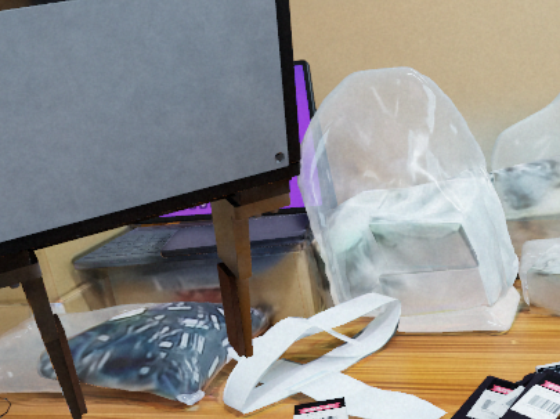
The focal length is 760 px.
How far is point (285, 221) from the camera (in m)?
0.844
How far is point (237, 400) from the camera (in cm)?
68.3
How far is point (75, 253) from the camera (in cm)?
88.6
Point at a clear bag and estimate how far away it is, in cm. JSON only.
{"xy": [400, 143], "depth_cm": 73.8}
